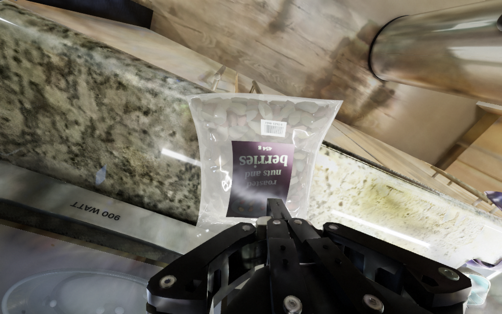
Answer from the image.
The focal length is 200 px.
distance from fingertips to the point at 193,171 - 0.147 metres.
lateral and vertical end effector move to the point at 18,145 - Left by 0.291 metres / up by 0.041 metres.
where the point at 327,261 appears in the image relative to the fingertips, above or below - Below.
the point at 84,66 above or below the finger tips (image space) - Above.
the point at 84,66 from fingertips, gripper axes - Left by 0.184 metres / up by 0.125 metres / forward by 0.081 metres.
